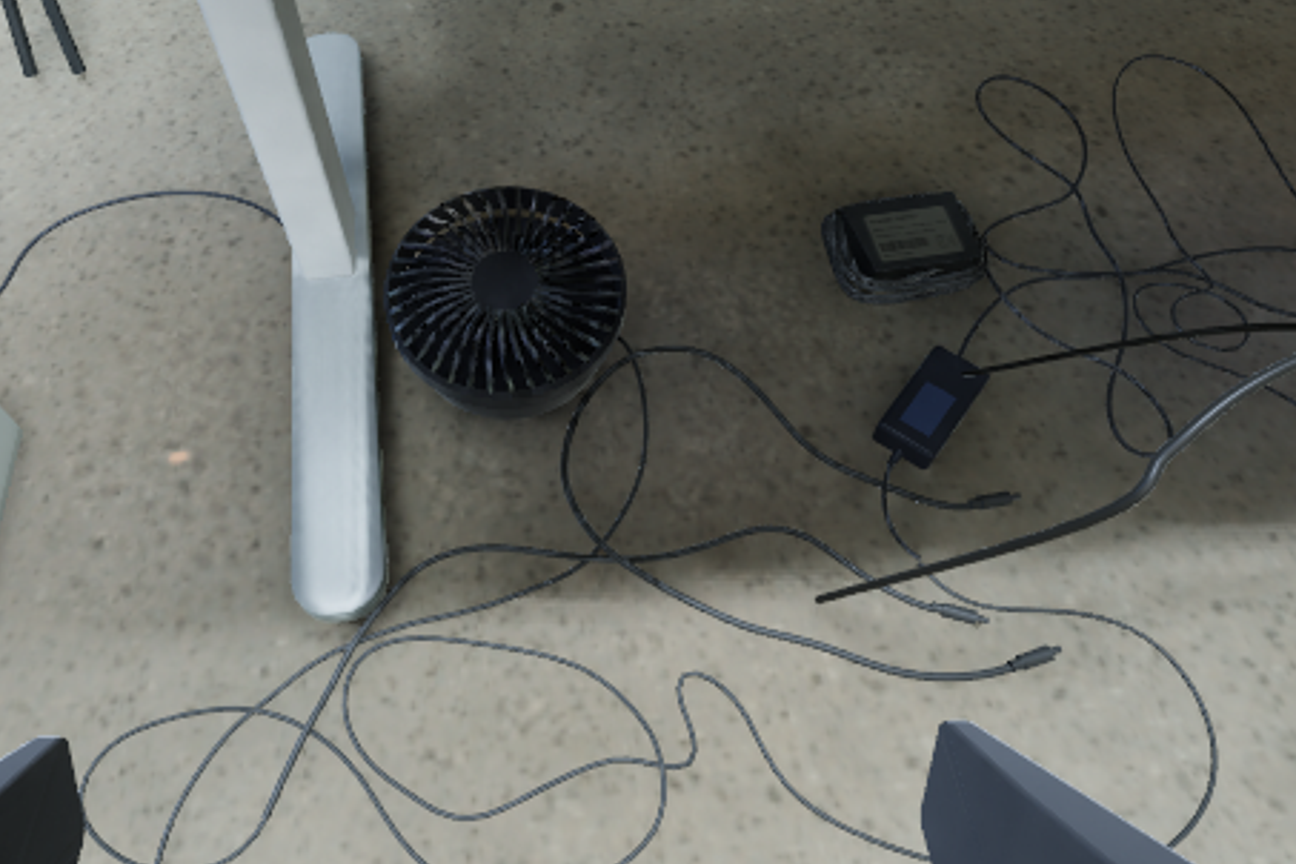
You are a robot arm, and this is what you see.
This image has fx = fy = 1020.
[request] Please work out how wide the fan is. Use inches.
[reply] 8.2 inches
